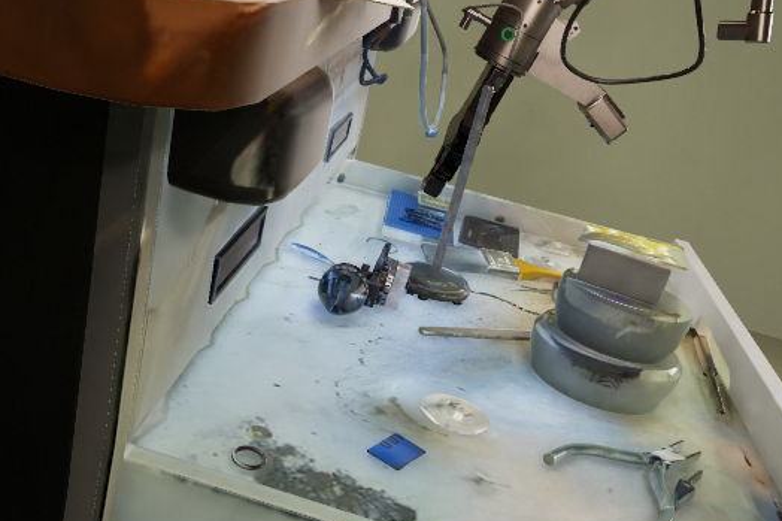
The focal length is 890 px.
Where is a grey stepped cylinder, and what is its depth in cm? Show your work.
Pixel: (648, 321)
Edge pixels: (559, 280), (692, 313)
Size in the image = sqrt((692 - 559)^2 + (313 - 280)^2) = 137 px
Physical size ≈ 10.1 cm
Depth = focal length * physical size / size in the image = 890 * 10.1 / 137 = 65.6 cm
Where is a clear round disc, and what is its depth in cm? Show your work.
Pixel: (464, 423)
Edge pixels: (420, 403), (489, 425)
Size in the image = sqrt((489 - 420)^2 + (425 - 403)^2) = 72 px
Physical size ≈ 5.0 cm
Depth = focal length * physical size / size in the image = 890 * 5.0 / 72 = 61.8 cm
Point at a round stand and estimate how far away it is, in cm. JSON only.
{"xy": [439, 278], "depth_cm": 84.0}
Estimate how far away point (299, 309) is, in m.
0.739
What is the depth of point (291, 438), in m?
0.562
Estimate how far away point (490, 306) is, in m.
0.833
